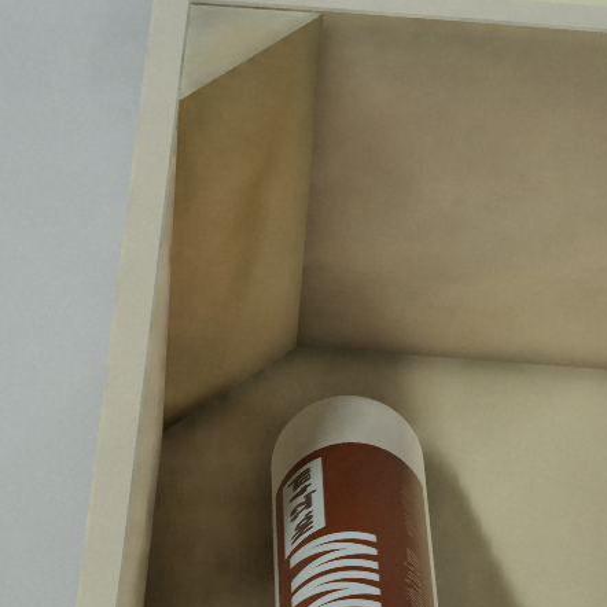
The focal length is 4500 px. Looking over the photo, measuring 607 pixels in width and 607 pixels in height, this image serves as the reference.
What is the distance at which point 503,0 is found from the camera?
504mm

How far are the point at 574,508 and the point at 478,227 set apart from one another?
3.5 cm

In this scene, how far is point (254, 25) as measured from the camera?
1.639 feet

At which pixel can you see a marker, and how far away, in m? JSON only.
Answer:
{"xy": [361, 514], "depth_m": 0.482}

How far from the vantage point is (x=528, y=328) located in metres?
0.539

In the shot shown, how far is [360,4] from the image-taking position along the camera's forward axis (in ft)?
1.646

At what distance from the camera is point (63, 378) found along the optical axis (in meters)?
0.545

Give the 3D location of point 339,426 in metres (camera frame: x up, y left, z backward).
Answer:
(-0.014, -0.004, -0.509)

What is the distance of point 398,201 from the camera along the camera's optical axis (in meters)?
0.524

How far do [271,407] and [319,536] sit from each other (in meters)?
0.060

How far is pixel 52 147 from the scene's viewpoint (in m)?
0.571

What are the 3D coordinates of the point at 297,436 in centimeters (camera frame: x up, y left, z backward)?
(-1.5, 0.1, -51.3)

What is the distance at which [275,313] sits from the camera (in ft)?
1.755
